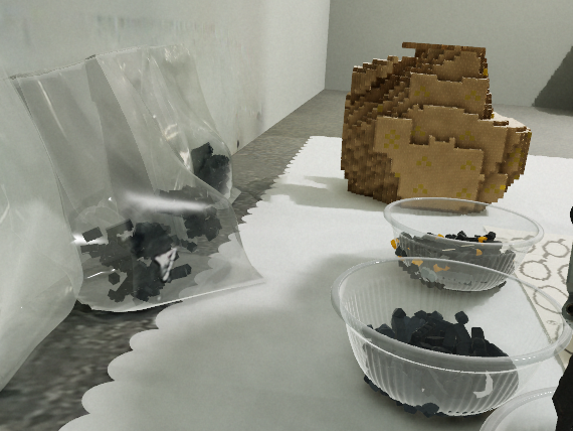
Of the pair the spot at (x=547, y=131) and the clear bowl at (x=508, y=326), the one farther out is the spot at (x=547, y=131).
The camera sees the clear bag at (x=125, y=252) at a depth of 40.9 cm.
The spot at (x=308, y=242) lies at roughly 60.4 cm from the camera.
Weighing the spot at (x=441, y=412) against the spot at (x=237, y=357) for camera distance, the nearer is the spot at (x=441, y=412).
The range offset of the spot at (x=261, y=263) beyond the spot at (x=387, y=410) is 21.6 cm.
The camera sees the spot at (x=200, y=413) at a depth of 31.7 cm.
